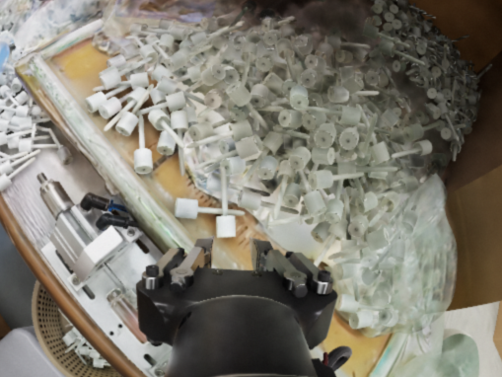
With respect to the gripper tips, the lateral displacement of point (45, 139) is 293 mm to the left.
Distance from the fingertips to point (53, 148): 326 mm.
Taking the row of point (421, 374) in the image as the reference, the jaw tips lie above it.
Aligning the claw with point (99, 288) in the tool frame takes 156 mm to the left and 87 mm down.
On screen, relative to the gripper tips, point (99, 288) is lower.
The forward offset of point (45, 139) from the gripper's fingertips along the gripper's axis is 158 mm.
